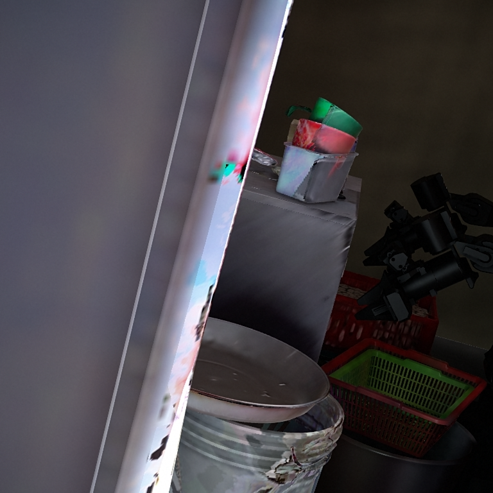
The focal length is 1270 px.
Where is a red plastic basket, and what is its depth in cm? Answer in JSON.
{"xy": [441, 429], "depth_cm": 235.6}
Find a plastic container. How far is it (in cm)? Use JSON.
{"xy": [298, 162], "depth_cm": 223.0}
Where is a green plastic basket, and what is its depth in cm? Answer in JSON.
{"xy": [355, 366], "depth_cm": 252.4}
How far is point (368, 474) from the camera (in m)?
2.35
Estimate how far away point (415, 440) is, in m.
2.33
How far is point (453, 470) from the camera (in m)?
2.39
